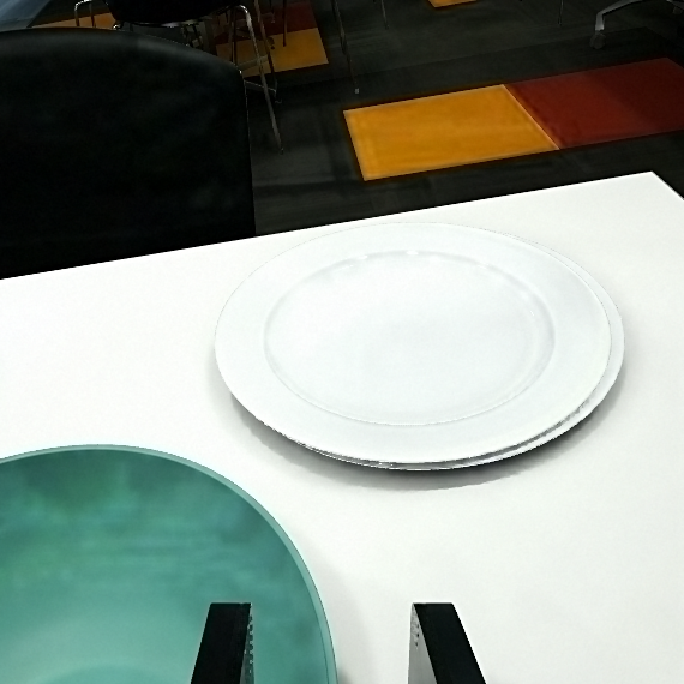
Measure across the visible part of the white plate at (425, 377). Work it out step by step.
Physical span ≈ 18.4 cm
Edge pixels: (213, 342), (611, 342)
Apparent span = 611 - 213 = 398 px
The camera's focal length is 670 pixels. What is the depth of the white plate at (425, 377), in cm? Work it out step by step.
Distance = focal length · physical span / apparent span = 670 · 18.4 / 398 = 31.0 cm
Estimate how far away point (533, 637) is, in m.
0.218
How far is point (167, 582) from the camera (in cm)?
23.1
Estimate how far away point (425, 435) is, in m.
0.270
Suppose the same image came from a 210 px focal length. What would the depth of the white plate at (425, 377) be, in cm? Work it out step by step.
Distance = focal length · physical span / apparent span = 210 · 18.4 / 398 = 9.7 cm
